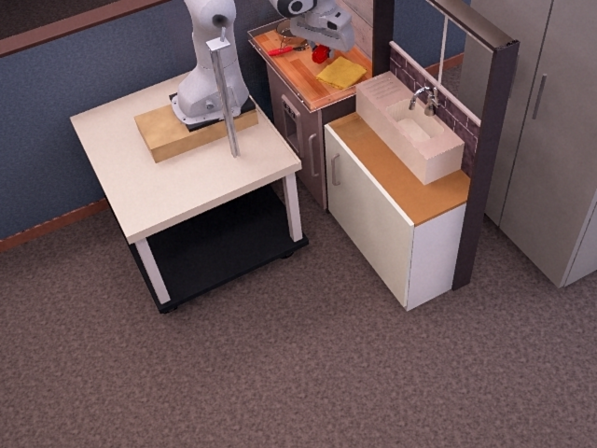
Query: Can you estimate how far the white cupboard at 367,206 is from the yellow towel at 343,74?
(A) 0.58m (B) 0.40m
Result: (B)
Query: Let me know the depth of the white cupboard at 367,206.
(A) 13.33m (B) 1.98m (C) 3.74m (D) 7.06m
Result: (B)
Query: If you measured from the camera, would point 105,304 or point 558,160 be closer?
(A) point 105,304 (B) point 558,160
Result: (B)
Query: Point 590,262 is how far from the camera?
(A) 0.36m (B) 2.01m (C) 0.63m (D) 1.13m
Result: (B)
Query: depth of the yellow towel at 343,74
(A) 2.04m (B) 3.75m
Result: (A)
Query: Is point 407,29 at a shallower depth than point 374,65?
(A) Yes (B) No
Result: (B)
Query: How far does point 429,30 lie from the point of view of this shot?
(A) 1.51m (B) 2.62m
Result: (B)
